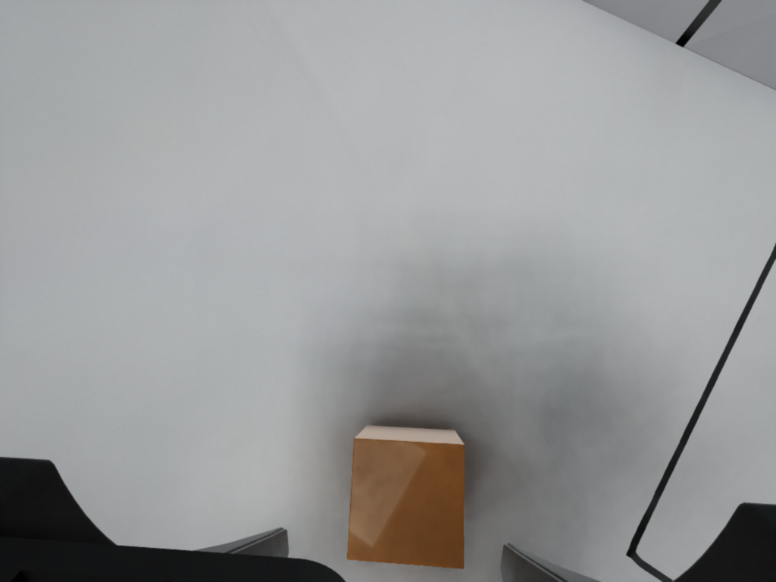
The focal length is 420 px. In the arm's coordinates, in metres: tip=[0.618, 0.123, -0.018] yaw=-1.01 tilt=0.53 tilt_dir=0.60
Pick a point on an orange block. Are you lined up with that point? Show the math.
Orange block: pixel (416, 495)
Spot straight below the gripper: (398, 512)
Offset right in the picture ≈ 0.008 m
Offset up in the picture ≈ 0.018 m
Picture right, in the arm's axes = (cos(yaw), sin(yaw)) = (cos(-1.01), sin(-1.01)) = (0.532, -0.847)
Picture up, in the arm's axes = (-sin(yaw), cos(yaw)) = (0.847, 0.532)
Move = offset right × picture right + offset up × picture up = 0.008 × (0.532, -0.847) + 0.018 × (0.847, 0.532) = (0.020, 0.003) m
Goal = tip + move = (0.618, 0.123) + (0.020, 0.003) = (0.638, 0.126) m
Length of the move = √(0.020² + 0.003²) = 0.02022 m
Lined up (within 0.02 m)? 0.02022 ≥ 0.02, so no
